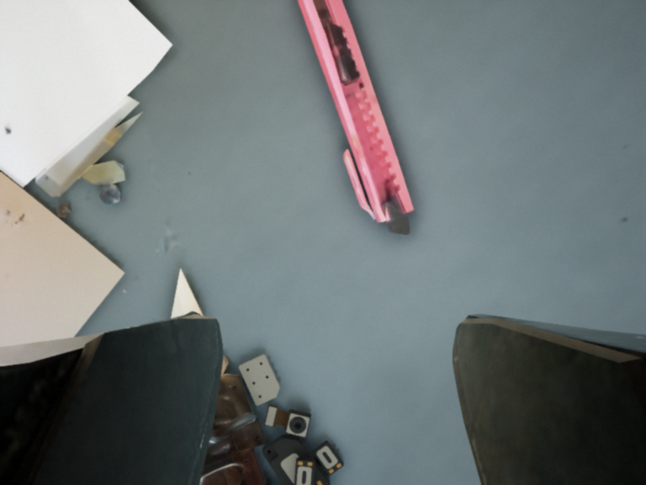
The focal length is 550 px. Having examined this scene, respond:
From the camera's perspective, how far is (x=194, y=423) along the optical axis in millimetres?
88

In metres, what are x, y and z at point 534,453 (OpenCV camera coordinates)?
(0.026, 0.026, 0.068)

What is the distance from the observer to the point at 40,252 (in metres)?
0.23

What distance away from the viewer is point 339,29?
0.22 m

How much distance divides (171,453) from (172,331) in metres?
0.02

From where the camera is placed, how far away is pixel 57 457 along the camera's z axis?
4.5cm

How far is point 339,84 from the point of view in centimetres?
22.1

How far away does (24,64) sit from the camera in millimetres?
227

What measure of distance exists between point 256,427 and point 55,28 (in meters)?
0.18

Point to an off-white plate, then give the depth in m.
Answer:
(268, 388), 0.224 m

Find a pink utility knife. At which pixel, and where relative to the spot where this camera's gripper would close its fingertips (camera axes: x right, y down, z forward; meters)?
[368,127], offset (0.016, -0.059, 0.120)

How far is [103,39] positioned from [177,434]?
0.645 ft

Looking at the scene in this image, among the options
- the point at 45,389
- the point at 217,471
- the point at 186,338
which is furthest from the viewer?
the point at 217,471

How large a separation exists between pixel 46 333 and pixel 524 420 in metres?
0.21

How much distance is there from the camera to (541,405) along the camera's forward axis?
0.212ft

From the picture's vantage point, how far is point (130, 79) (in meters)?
0.23

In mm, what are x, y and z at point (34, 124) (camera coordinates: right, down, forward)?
(-119, -49, 227)

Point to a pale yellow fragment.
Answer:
(110,169)

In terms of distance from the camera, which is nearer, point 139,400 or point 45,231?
point 139,400

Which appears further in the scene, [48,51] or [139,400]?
[48,51]
